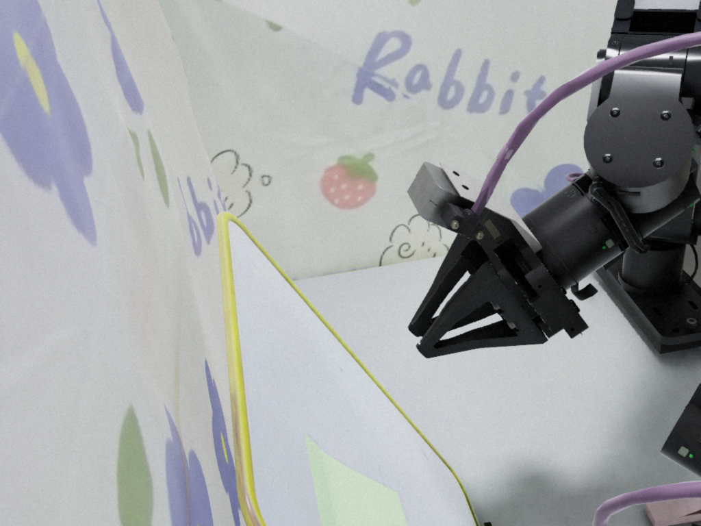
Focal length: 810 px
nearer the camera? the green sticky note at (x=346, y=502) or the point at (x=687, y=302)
The green sticky note at (x=346, y=502)
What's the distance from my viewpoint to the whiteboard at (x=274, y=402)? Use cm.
Around 41.6 centimeters
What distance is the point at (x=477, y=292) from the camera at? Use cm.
Around 51.4 centimeters
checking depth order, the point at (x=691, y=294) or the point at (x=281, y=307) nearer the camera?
The point at (x=281, y=307)
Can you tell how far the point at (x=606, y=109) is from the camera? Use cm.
Around 44.9 centimeters
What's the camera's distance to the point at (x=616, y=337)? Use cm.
Around 89.9 centimeters
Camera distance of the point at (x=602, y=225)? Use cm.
Around 50.9 centimeters
